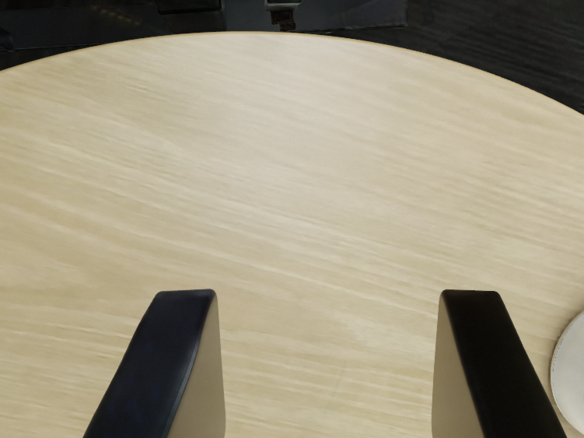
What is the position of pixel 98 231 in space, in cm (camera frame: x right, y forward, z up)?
(-11.6, 43.5, -0.8)

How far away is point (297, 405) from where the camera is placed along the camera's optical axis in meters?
0.449

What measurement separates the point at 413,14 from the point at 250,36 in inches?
31.90

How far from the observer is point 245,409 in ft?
1.469

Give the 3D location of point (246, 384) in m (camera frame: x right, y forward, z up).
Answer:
(-0.028, 0.447, -0.104)

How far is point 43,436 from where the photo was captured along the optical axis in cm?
44.2

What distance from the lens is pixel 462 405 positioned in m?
0.069

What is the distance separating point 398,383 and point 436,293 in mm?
63

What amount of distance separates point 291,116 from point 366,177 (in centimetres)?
6.0

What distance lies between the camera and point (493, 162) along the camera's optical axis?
1.456ft

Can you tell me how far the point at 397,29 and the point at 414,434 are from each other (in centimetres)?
85.6

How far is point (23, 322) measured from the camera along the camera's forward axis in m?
0.437

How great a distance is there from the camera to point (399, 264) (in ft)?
1.462

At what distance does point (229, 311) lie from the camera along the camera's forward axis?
44.2cm

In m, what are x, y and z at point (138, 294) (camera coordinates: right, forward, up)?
(-0.094, 0.439, -0.046)

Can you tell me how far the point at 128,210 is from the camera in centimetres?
43.5

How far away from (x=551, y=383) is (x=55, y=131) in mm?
347

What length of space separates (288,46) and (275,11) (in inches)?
1.73
